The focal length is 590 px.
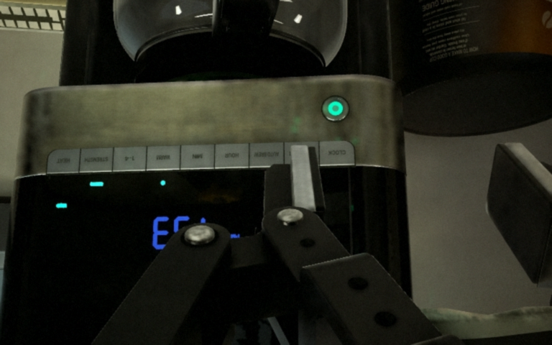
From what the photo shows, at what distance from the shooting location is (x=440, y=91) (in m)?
0.468

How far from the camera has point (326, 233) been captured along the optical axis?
11.6cm

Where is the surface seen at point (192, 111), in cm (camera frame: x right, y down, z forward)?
(-4.0, -3.0, 28.1)

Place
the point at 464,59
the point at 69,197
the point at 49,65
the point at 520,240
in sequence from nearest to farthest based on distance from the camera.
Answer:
the point at 520,240 → the point at 69,197 → the point at 464,59 → the point at 49,65

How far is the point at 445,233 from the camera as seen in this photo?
1.996ft

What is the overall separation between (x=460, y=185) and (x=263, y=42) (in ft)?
1.258

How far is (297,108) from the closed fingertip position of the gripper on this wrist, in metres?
0.116

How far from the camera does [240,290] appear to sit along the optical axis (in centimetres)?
11.6

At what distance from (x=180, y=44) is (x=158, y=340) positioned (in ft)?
0.810

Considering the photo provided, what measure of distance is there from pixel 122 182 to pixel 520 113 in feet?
1.252

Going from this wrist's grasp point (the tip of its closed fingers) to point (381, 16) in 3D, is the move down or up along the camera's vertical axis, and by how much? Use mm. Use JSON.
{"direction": "up", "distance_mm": 93}

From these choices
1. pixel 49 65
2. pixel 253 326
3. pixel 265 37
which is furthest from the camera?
pixel 49 65

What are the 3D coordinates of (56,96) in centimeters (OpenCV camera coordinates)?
(-10.9, -3.8, 29.0)

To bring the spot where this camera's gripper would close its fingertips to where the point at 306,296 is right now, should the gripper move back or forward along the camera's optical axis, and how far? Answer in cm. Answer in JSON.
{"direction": "back", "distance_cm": 6.9}

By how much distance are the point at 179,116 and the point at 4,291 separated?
117 millimetres

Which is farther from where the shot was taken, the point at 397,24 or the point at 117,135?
the point at 397,24

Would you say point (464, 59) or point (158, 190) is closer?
point (158, 190)

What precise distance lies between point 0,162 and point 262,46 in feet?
1.493

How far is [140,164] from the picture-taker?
10.87 inches

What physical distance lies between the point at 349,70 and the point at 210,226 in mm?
295

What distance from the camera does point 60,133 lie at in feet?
0.935

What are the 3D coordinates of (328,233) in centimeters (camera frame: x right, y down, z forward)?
(1.0, 1.2, 11.6)

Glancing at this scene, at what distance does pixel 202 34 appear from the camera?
31.3 cm

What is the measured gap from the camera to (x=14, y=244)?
0.278 meters

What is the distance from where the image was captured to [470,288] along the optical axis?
59.9cm

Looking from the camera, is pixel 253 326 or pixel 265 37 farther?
pixel 265 37

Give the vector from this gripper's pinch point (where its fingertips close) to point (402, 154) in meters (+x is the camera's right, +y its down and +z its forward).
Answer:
(0.025, -0.008, 0.117)
